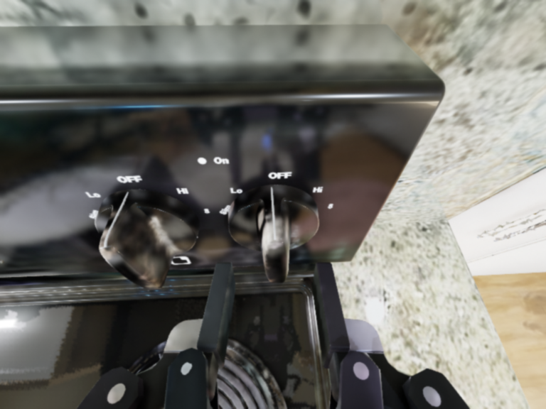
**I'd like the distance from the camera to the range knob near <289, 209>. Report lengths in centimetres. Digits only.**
11.7

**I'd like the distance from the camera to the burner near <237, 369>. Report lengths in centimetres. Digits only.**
26.9

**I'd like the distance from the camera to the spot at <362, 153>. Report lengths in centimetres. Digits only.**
10.7

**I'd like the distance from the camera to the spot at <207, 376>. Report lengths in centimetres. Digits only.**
7.2

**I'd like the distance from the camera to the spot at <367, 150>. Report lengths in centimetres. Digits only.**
10.6

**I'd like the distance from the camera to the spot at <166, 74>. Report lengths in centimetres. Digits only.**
8.9

